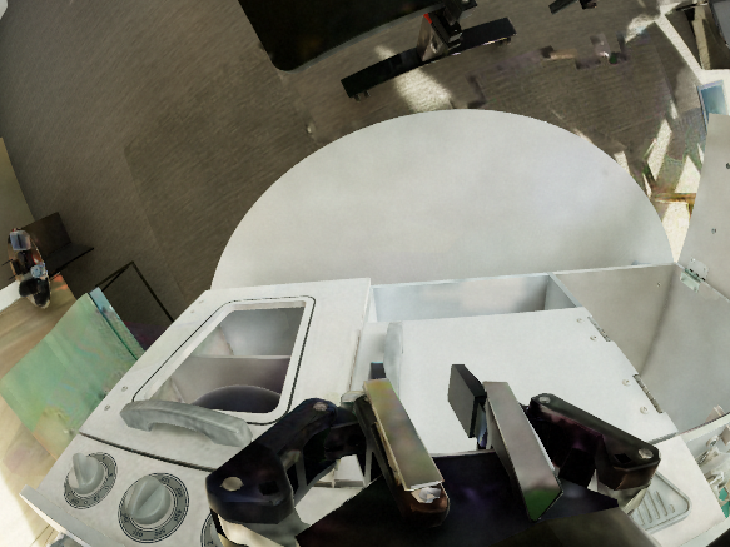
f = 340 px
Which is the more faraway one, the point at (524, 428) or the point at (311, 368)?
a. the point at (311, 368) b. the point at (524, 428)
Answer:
a.
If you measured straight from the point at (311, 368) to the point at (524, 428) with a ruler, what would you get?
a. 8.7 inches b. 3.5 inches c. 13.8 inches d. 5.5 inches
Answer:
a.
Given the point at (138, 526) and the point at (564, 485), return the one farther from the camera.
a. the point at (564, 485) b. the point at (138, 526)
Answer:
b.
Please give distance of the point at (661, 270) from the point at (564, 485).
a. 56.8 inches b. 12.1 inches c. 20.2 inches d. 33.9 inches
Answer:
c.
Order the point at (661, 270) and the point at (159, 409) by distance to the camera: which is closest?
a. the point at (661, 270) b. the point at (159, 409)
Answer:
b.
